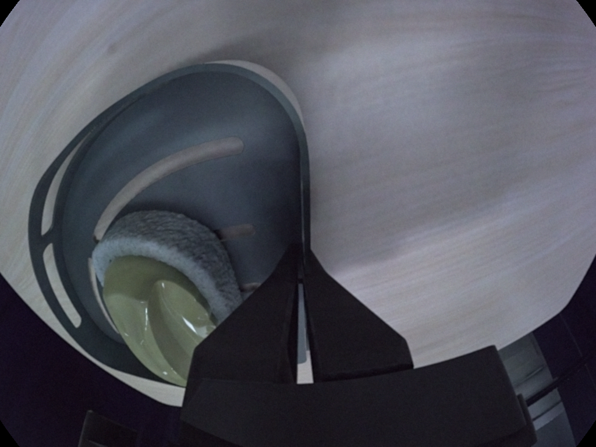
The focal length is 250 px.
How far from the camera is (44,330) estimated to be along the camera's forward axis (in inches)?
22.77

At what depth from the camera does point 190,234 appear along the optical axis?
0.324 ft

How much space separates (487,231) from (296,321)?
0.420 feet

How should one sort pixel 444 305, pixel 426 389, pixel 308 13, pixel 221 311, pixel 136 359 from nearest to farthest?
pixel 426 389, pixel 308 13, pixel 221 311, pixel 444 305, pixel 136 359

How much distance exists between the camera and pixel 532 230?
4.89 inches

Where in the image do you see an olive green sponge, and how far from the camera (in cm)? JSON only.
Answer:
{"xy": [149, 286], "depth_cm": 8.4}

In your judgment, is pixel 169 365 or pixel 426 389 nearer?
pixel 426 389

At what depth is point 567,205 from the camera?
112 mm

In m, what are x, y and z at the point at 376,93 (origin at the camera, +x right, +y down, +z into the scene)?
(0.031, -0.051, 0.084)

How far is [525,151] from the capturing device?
0.09 meters

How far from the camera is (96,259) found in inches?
3.64

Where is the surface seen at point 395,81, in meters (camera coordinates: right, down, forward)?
(0.038, -0.056, 0.081)

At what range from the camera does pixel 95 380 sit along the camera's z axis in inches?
28.04

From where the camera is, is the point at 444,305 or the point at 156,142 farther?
the point at 444,305

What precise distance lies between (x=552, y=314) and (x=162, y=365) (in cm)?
49.7

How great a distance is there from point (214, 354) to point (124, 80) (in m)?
0.11

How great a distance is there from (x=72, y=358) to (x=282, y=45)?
1377 mm

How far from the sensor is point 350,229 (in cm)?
12.0
